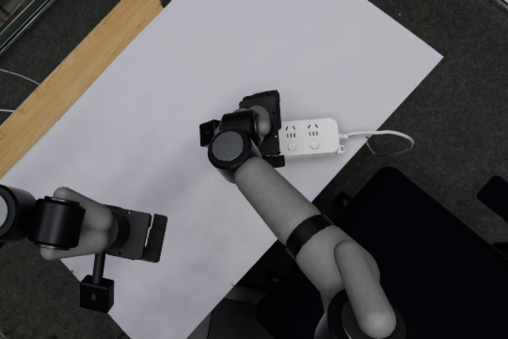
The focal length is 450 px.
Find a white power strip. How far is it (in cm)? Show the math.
Pixel: (305, 140)
Endpoints: (311, 119), (314, 157)
Span in pixels = √((314 − 311)² + (157 − 119)²) = 38 px
Real span ≈ 7.1 cm
Depth = focal length × real span ÷ span in pixels = 450 × 7.1 ÷ 38 = 84.1 cm
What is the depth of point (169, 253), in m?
0.878
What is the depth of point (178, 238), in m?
0.881
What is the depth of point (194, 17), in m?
0.953
